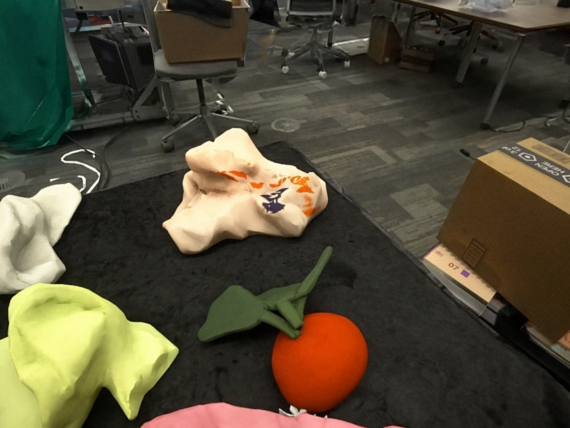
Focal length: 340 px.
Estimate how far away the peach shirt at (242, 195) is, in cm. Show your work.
True size ≈ 14.1 cm
Endpoints: (231, 128), (249, 235)
Size in pixels = √((249 - 231)² + (235 - 128)²) = 109 px
Depth = focal length · true size / size in pixels = 340 · 14.1 / 109 = 44.0 cm
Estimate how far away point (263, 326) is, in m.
0.352
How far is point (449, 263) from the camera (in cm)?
85.0
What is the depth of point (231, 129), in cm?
44.7
